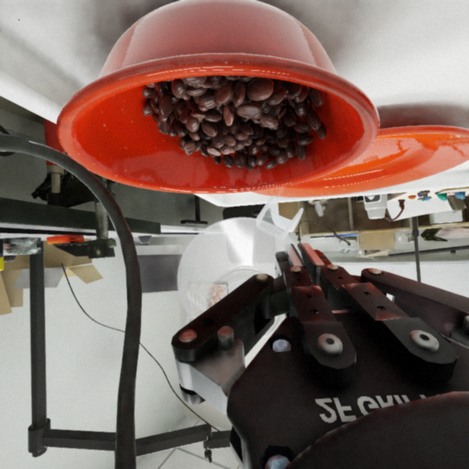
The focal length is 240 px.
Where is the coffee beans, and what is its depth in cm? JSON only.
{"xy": [188, 116], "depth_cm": 13.5}
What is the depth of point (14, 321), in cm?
138.9
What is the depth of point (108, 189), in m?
0.352
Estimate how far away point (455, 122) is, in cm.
22.6
